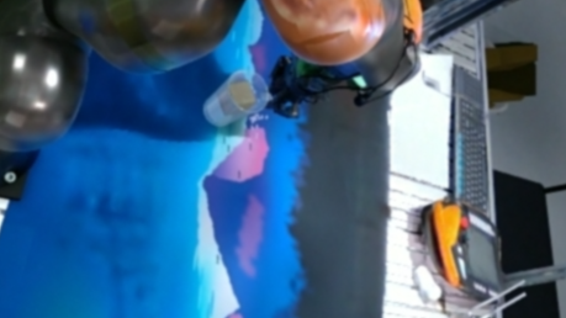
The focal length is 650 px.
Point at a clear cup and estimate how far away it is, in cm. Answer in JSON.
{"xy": [228, 112], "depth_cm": 127.3}
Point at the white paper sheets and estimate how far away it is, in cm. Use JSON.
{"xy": [422, 134], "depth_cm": 175.1}
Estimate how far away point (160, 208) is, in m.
1.220
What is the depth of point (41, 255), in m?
1.068
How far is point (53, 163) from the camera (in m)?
1.131
